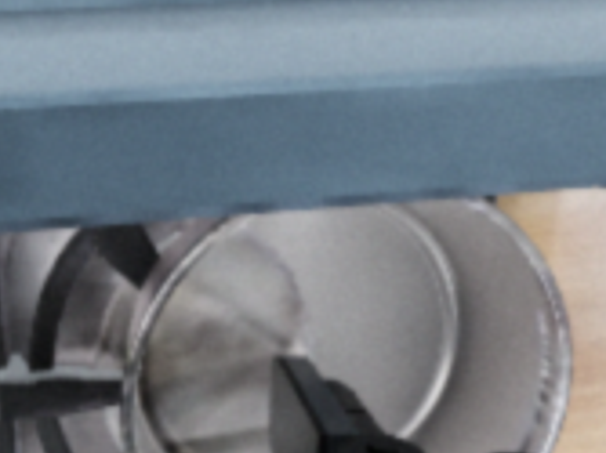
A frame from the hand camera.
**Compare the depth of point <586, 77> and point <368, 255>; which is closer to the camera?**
Point <586, 77>

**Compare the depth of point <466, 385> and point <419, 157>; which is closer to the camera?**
Point <419, 157>

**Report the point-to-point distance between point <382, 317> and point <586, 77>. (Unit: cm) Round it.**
16 centimeters

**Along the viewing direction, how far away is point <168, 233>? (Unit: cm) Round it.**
18 centimeters

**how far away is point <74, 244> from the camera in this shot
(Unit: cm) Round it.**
16 centimeters

